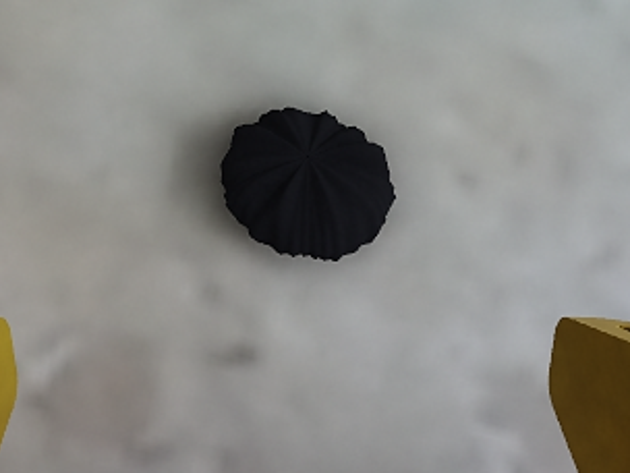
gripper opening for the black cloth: 56 millimeters
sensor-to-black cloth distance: 189 millimeters
